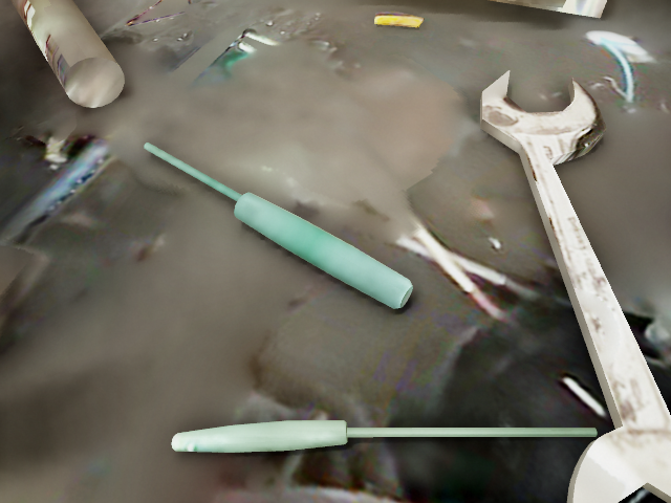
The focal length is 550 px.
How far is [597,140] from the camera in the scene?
0.278m

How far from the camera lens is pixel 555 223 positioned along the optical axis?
0.247 meters

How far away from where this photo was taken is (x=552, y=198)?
255 mm

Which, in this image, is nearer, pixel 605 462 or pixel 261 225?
pixel 605 462

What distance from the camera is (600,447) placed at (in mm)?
193

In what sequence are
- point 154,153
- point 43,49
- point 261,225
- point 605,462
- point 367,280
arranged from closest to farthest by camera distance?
point 605,462, point 367,280, point 261,225, point 154,153, point 43,49

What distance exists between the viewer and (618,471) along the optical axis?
0.189m

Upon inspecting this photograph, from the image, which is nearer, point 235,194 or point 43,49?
point 235,194

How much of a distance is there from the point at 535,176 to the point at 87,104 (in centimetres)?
24.9

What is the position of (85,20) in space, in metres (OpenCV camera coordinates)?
(-0.151, -0.139, 0.331)

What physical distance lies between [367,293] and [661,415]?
117 millimetres

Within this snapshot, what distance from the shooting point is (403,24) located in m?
0.344

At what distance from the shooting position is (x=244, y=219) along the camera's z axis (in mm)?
257

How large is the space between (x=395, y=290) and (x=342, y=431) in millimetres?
61

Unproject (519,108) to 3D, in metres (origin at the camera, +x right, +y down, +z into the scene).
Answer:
(0.096, -0.075, 0.288)

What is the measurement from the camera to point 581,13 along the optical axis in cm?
33.9
